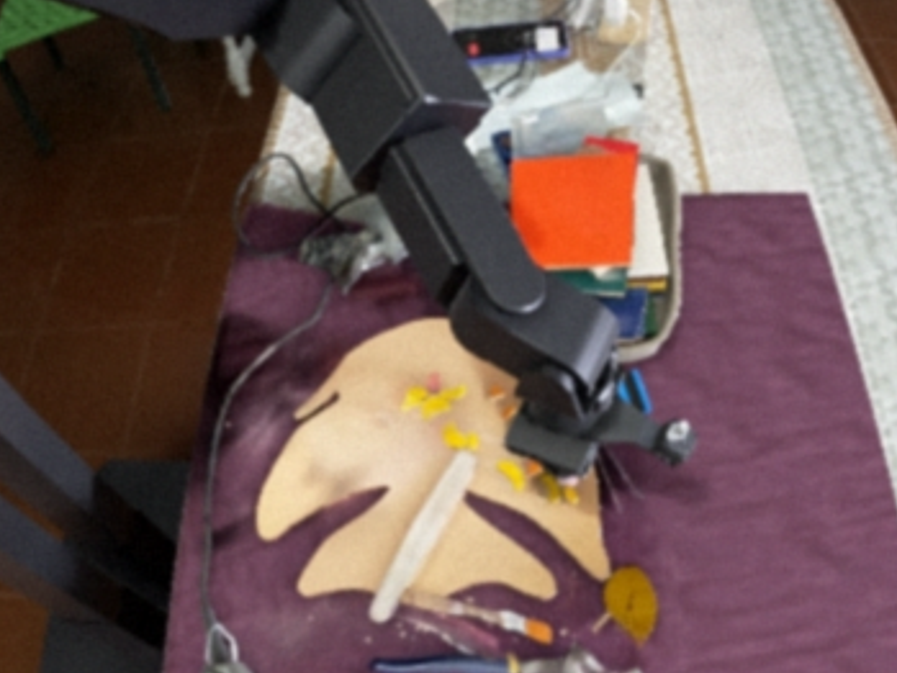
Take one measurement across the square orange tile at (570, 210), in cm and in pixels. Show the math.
Physical size ~ 12.5 cm
Edge pixels: (511, 210), (632, 210)
Size in pixels = 632 - 511 = 121 px
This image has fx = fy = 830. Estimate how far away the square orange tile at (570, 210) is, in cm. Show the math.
Distance = focal length * physical size / size in pixels = 830 * 12.5 / 121 = 85.7 cm
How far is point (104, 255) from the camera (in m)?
1.86
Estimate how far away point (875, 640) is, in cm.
67.5
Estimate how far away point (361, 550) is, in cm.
71.0
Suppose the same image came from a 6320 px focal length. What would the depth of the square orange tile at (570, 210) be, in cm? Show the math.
Distance = focal length * physical size / size in pixels = 6320 * 12.5 / 121 = 652.9 cm
